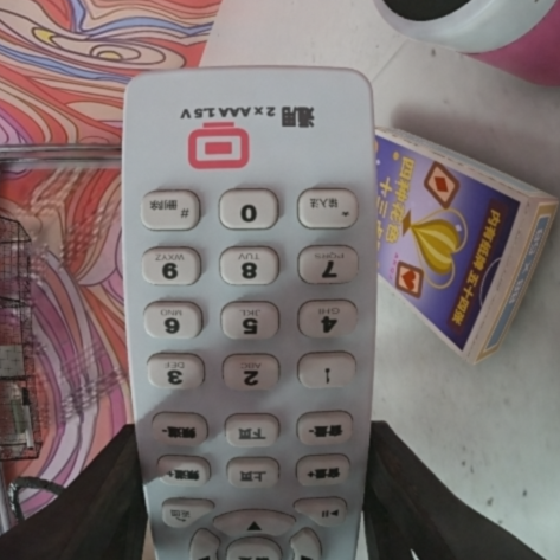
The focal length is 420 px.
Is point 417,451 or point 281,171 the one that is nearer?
point 281,171

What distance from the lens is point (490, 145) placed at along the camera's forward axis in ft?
0.431

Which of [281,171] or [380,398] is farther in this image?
[380,398]

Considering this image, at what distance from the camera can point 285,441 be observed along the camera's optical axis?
0.083m

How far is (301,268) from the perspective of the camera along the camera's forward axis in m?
0.076

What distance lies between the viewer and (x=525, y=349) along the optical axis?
0.126 metres

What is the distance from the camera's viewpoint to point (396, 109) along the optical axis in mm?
176

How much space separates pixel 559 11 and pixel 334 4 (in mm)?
181

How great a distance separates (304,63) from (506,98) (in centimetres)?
16.4

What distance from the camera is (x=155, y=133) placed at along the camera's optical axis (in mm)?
73

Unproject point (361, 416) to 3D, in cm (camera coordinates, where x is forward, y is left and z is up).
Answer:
(8.3, -1.7, -2.8)

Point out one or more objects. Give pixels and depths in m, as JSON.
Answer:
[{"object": "colourful card pack", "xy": [469, 220], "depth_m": 0.124}, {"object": "white remote control", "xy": [235, 199], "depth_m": 0.074}]

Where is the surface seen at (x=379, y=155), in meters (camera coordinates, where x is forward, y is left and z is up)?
(0.164, -0.041, 0.050)

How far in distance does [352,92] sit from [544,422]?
0.120m

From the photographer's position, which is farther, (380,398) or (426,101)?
(380,398)

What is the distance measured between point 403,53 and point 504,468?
17.7cm

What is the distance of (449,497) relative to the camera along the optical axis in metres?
0.066

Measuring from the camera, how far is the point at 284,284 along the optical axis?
78 mm
